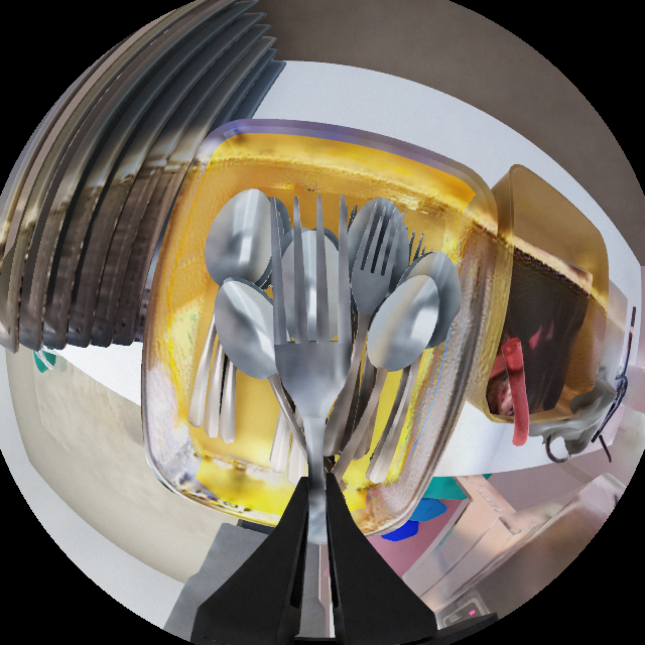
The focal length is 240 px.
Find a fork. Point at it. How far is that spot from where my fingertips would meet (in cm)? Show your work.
Where the fingertips would meet: at (317, 480), depth: about 9.2 cm
Fork: at (326, 369), depth: about 8.1 cm
Forward = object depth - fingertip depth = 8.1 - 9.2 = -1.1 cm
Right of the fingertips: about 0.4 cm
Down from the fingertips: about -5.6 cm
Total distance = sqrt(forward^2 + right^2 + down^2) = sqrt((-1.1)^2 + 0.4^2 + (-5.6)^2) = 5.7 cm
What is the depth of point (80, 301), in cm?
8.4
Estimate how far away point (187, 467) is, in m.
0.155
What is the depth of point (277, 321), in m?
0.076
